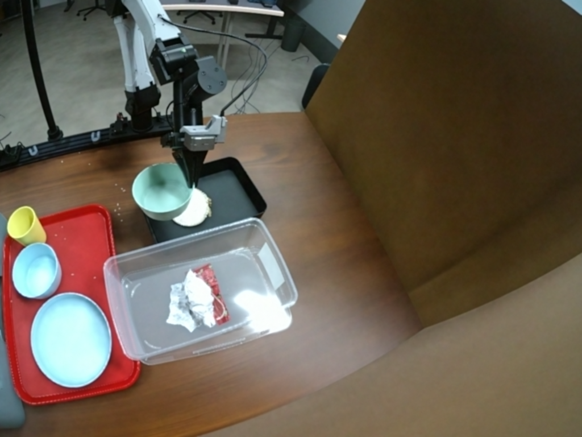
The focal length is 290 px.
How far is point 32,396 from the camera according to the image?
30.7 cm

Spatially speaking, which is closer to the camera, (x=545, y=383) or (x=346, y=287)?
(x=545, y=383)

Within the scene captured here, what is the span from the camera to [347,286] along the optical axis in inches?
25.64

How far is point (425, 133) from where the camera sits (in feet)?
1.832

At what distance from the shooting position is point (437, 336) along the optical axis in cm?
46.7

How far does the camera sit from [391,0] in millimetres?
524

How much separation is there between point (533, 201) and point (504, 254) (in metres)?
0.119

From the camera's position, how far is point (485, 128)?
430mm

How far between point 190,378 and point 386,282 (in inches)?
20.02

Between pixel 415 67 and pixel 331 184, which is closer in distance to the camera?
pixel 415 67

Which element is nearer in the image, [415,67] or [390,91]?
[415,67]

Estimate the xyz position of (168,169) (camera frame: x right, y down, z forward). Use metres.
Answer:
(-0.245, -0.097, 0.530)

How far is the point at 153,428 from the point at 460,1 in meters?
1.001

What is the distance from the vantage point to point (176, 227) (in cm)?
60.5

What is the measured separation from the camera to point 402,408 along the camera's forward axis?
0.227 metres

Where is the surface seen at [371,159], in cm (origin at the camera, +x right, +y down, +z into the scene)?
(21.6, -15.7, 73.0)

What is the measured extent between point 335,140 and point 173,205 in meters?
0.539
